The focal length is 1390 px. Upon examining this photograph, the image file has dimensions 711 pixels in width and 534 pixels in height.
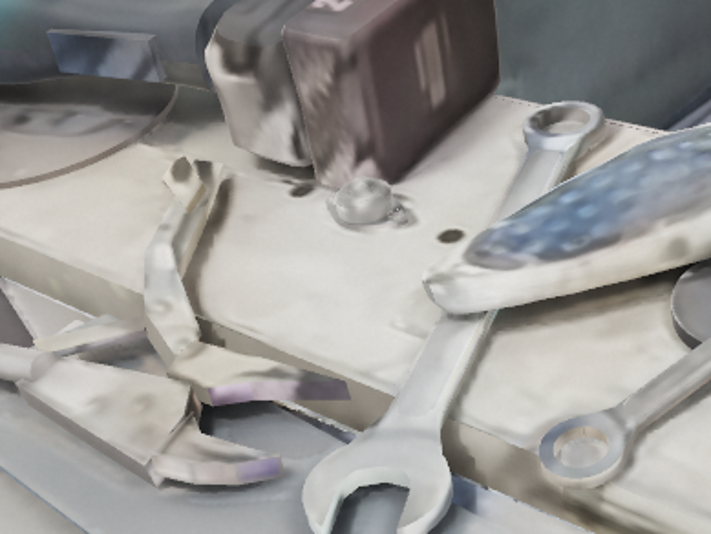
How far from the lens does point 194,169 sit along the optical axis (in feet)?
2.14

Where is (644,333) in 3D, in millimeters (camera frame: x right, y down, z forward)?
(104, 24, 498)

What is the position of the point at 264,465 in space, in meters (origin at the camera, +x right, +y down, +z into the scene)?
(-0.031, 0.067, 0.473)

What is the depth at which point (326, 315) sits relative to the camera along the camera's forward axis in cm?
54.8

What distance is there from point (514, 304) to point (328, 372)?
0.07m

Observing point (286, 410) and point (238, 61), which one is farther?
point (238, 61)

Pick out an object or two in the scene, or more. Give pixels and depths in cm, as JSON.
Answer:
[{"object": "small silver metal hardware", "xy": [357, 202], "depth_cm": 59.7}, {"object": "large silver wrench", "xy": [424, 408], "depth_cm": 47.3}]

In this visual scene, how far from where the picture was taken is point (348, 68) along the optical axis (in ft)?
1.94

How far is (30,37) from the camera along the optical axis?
0.73 meters

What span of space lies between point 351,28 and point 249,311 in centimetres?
12.9

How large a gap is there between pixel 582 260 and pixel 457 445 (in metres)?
0.08

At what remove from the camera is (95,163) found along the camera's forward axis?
70.4 cm

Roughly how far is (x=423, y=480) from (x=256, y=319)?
0.14m

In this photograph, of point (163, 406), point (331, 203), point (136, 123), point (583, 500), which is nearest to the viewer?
point (583, 500)

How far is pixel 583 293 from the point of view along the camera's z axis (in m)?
0.53

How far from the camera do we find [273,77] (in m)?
0.62

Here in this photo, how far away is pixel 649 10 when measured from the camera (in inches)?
80.34

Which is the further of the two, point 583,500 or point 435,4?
point 435,4
